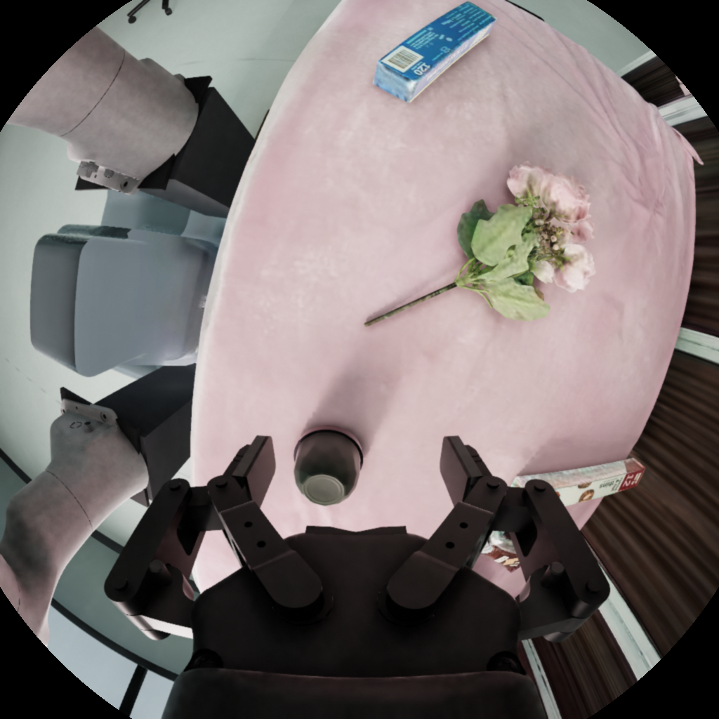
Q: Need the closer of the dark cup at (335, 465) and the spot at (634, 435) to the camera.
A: dark cup at (335, 465)
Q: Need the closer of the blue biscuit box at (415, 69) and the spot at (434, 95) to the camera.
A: blue biscuit box at (415, 69)
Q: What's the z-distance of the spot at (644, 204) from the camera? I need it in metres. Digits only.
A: 0.256
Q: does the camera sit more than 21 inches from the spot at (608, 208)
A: Nope.
